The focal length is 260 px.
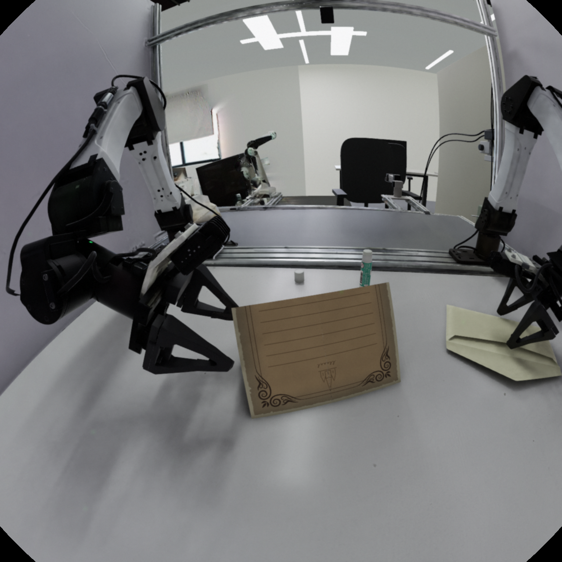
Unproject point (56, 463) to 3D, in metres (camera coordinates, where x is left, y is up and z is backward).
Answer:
(0.266, -0.216, -0.163)

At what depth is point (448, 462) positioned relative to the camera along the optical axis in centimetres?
17.1

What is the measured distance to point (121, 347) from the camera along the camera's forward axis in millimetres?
357

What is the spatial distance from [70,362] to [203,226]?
14.26 inches

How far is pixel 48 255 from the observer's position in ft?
0.47

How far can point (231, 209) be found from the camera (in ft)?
3.62

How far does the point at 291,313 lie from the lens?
10.49 inches

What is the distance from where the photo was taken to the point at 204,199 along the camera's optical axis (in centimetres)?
103.9

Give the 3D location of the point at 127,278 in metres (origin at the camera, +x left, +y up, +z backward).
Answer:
(0.151, 0.003, -0.222)

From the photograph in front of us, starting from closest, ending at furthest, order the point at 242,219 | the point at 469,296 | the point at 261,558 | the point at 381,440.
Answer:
the point at 261,558
the point at 381,440
the point at 469,296
the point at 242,219

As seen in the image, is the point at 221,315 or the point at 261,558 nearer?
the point at 261,558

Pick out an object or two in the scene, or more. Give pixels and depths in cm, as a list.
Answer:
- tan letter [287, 364]: 26.1 cm
- cream envelope [469, 334]: 31.5 cm

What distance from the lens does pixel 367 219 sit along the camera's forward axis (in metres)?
0.88

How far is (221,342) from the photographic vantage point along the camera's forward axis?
1.198 feet

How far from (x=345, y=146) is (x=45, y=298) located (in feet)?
7.05

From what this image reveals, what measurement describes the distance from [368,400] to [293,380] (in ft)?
0.30

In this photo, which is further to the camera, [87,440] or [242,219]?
[242,219]

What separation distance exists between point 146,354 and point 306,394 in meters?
0.17
